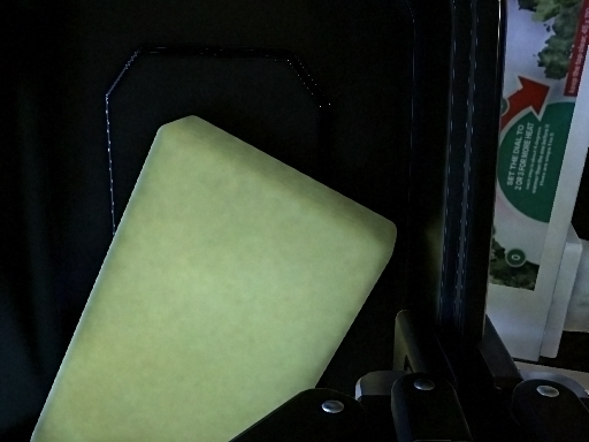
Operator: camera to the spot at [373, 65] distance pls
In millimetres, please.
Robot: 180 mm
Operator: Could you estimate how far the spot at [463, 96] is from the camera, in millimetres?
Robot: 141 mm
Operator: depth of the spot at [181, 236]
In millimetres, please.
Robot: 178 mm
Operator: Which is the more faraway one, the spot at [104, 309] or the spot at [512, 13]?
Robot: the spot at [512, 13]
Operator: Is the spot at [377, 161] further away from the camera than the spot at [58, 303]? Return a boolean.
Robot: false
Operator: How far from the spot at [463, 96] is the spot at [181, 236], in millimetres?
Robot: 80 mm
